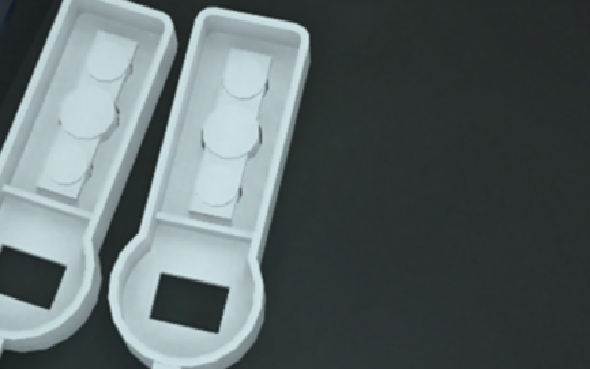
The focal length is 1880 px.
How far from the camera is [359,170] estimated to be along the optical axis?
0.279m

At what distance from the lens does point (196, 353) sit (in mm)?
269

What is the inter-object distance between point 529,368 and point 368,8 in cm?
6.0

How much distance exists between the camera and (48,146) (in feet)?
0.916

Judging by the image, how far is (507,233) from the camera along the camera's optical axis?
275 millimetres

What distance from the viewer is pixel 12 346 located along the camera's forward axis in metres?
0.268

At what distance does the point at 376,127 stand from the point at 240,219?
2.5cm

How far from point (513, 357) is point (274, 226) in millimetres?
39

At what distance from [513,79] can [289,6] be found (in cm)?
3.6

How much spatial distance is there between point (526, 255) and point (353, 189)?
27 mm

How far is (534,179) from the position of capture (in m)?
0.278

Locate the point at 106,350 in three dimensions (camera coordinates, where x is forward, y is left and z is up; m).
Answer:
(0.271, 0.027, -0.024)

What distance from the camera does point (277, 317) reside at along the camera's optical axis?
0.272 metres

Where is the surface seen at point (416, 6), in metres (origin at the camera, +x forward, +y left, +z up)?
(0.287, -0.018, 0.027)

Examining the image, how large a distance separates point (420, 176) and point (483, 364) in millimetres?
30

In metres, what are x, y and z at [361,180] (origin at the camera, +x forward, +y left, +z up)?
(0.278, -0.010, 0.001)

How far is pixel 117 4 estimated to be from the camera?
10.97 inches

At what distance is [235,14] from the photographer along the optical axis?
0.911 feet
